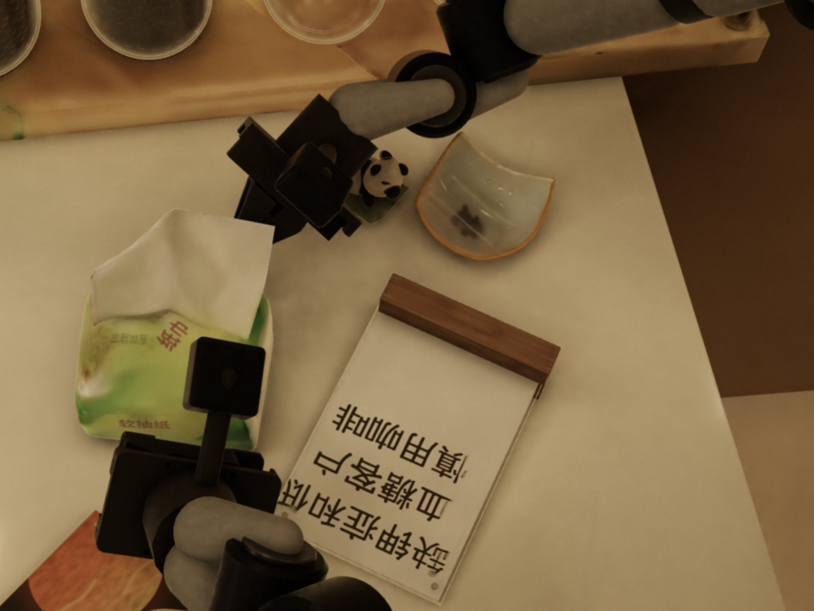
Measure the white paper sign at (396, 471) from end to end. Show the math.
True size ≈ 19.7 cm
Edge pixels: (353, 565), (474, 309)
Size in the image = sqrt((474 - 353)^2 + (565 - 309)^2) = 283 px
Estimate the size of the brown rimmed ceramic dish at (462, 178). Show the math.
True size ≈ 9.4 cm
Edge pixels: (427, 176), (536, 232)
Size in the image = sqrt((536 - 427)^2 + (232 - 176)^2) = 123 px
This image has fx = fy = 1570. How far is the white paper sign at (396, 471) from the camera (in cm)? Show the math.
Distance from the camera = focal length * true size / size in the image = 1570 * 19.7 / 283 = 109.3 cm
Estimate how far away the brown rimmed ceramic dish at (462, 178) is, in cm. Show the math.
Distance from the camera = focal length * true size / size in the image = 1570 * 9.4 / 123 = 120.0 cm
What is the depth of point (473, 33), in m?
1.058
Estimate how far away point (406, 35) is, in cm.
124.0
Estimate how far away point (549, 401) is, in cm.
112.7
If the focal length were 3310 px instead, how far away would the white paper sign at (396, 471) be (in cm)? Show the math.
Distance from the camera = focal length * true size / size in the image = 3310 * 19.7 / 283 = 230.4 cm
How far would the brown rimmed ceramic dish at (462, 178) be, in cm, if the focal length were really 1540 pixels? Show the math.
Distance from the camera = focal length * true size / size in the image = 1540 * 9.4 / 123 = 117.7 cm
